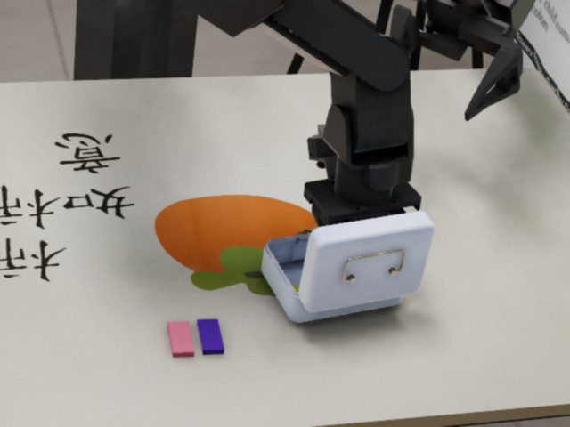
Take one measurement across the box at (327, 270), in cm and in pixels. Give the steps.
Actual span ≈ 17.0 cm
Endpoints: (268, 282), (429, 252)
Span in pixels = sqrt((429 - 268)^2 + (282 - 252)^2) = 164 px
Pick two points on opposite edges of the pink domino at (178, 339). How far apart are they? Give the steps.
Actual span ≈ 2.1 cm
Endpoints: (170, 341), (191, 337)
Span in pixels = sqrt((191 - 170)^2 + (341 - 337)^2) = 21 px
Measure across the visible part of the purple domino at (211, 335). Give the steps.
Actual span ≈ 2.2 cm
Endpoints: (199, 338), (220, 334)
Span in pixels = sqrt((220 - 199)^2 + (338 - 334)^2) = 21 px
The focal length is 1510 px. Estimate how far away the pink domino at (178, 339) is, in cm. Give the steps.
Distance from the camera = focal length * actual span / span in pixels = 1510 * 2.1 / 21 = 151.0 cm
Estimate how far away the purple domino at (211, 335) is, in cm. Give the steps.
Distance from the camera = focal length * actual span / span in pixels = 1510 * 2.2 / 21 = 158.2 cm
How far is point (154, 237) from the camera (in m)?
1.58
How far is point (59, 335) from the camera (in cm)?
144.0
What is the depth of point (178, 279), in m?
1.53
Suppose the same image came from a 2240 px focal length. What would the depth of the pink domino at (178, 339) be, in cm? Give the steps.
Distance from the camera = focal length * actual span / span in pixels = 2240 * 2.1 / 21 = 224.0 cm
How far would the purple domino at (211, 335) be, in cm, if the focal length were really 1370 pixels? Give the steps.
Distance from the camera = focal length * actual span / span in pixels = 1370 * 2.2 / 21 = 143.5 cm
